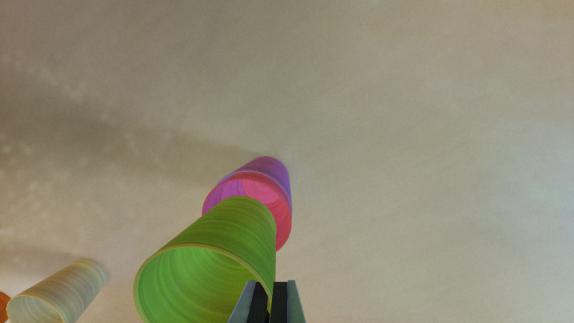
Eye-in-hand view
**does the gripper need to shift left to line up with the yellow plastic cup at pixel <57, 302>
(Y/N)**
Y

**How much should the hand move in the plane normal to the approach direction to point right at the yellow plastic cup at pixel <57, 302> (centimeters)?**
It's 26.7cm left and 10.0cm down.

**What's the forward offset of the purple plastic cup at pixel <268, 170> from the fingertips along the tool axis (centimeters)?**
10.4cm or so.

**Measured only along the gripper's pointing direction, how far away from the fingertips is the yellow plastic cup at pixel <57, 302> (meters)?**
Around 0.168m to go.

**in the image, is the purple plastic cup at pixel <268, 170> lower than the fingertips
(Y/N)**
N.

